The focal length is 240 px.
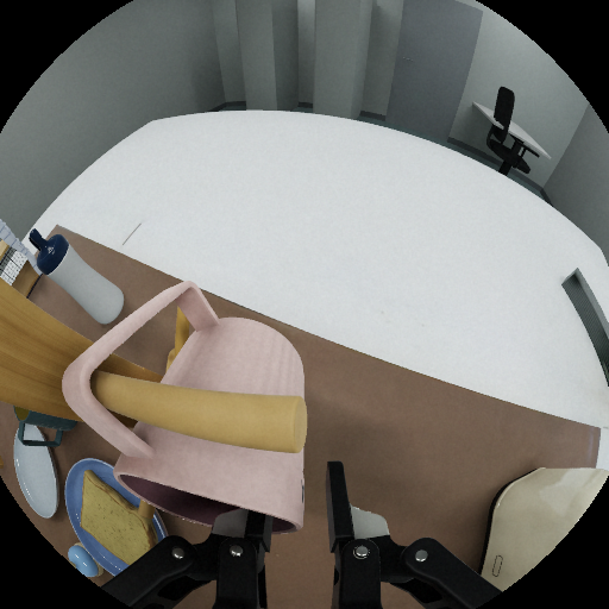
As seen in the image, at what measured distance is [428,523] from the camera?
178 millimetres

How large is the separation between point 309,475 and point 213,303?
0.254 m

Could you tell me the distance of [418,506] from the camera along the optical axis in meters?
0.193

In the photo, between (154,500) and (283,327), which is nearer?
(154,500)

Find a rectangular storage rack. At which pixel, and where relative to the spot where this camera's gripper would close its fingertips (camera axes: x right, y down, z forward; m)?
[32, 277], offset (-0.730, -0.148, 0.253)

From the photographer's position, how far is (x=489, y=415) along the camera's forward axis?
23.9 cm

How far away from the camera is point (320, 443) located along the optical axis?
23.9cm

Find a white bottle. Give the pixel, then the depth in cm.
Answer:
(95, 294), 25.8 cm

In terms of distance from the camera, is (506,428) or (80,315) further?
(80,315)

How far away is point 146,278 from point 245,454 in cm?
38.4

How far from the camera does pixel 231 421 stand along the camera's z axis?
36 millimetres

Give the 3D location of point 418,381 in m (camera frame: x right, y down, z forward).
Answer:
(0.143, 0.097, 0.270)

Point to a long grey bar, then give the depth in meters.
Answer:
(570, 286), 0.321 meters

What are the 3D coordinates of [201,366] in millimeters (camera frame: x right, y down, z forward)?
(-44, 27, 94)

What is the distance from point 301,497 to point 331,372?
0.210 meters

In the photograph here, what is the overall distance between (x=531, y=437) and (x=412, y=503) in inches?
8.91

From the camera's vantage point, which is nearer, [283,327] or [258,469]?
[258,469]

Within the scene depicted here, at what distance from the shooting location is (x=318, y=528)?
0.187 meters

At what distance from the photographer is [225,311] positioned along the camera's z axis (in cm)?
31.7

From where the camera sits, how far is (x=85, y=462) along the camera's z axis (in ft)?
0.591
